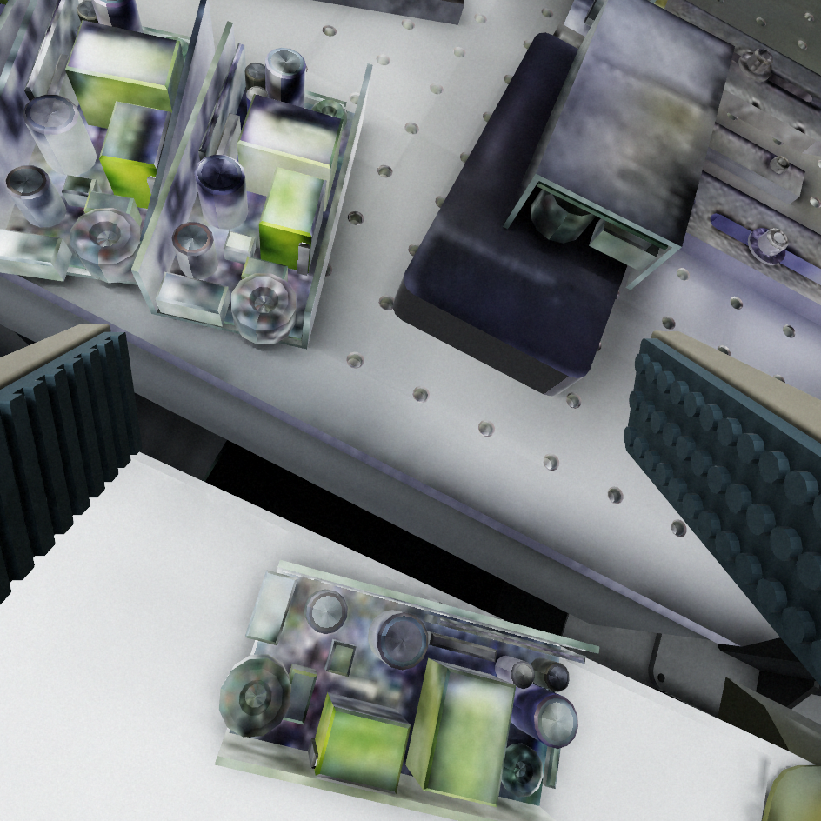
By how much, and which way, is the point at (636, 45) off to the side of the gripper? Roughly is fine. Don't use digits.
Right nine centimetres.
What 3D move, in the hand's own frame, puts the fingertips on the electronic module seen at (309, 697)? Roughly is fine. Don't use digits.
Left two centimetres, then down eleven centimetres, then forward three centimetres.
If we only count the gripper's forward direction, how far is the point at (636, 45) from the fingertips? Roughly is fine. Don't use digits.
Thirteen centimetres.
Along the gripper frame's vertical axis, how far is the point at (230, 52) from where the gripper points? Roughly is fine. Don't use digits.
Up seven centimetres.
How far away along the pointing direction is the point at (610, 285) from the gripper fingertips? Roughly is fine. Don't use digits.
Eleven centimetres.
